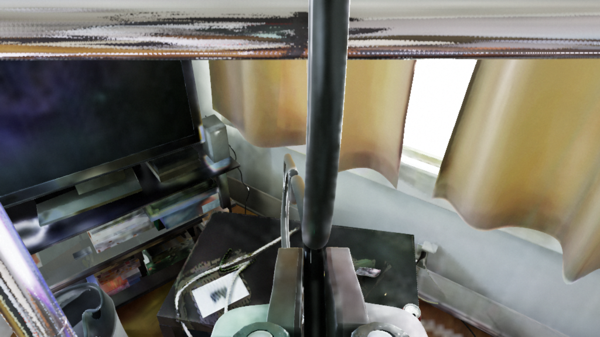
Camera-to-white paper card at (205, 302) range?
a. 7.4 ft
b. 4.6 ft
c. 11.7 ft
d. 18.7 ft
Answer: b.
What's the distance from my viewpoint to the surface at (342, 270)?
a. 0.3 ft
b. 0.2 ft
Answer: a.
Could you estimate how far the white rope at (191, 281) is from the camera?
a. 9.7 ft
b. 39.0 ft
c. 19.4 ft
d. 4.8 ft
Answer: d.
